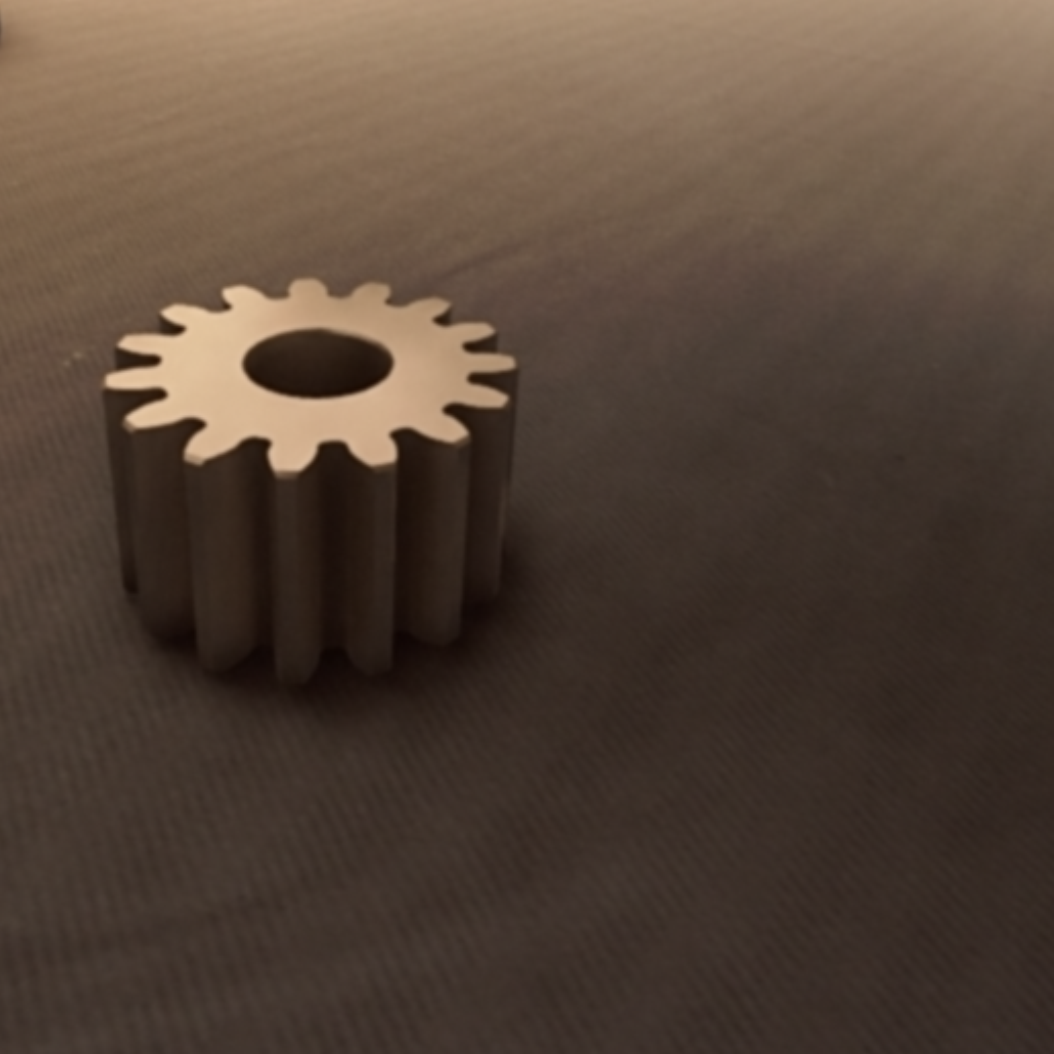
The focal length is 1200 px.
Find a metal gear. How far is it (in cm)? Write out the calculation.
Location: (357, 506)
Edge pixels: (114, 501), (511, 459)
Apparent size = √((511 − 114)² + (501 − 459)²) = 399 px
Actual size ≈ 4.1 cm
Distance from the camera = focal length × actual size / apparent size = 1200 × 4.1 / 399 = 12.3 cm
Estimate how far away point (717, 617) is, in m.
0.138
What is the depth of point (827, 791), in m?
0.117
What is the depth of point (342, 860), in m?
0.104
